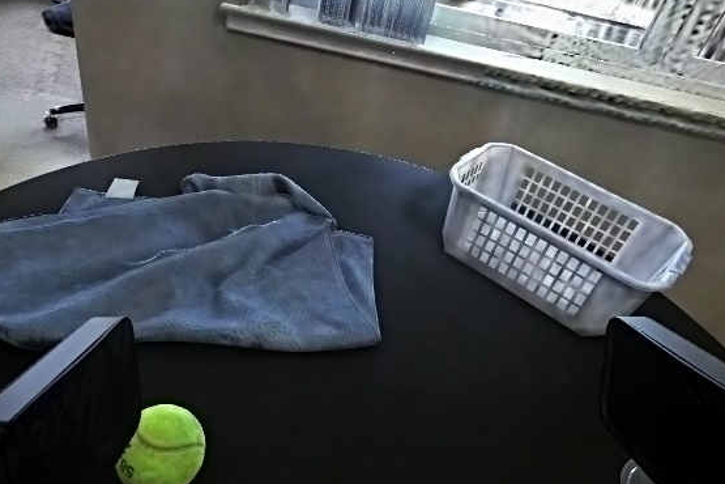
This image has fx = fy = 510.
The spot at pixel column 256, row 356, left or right of the fingertips, and how much?
A) right by 8 cm B) left by 8 cm
B)
Does the robot need to move its hand up or down, as its camera sees things, to point at the spot at pixel column 256, row 356?
A) down B) up
A)
how far away is the spot at pixel column 256, row 356 from the camera in this shot
A) 52 cm B) 27 cm C) 99 cm
A)
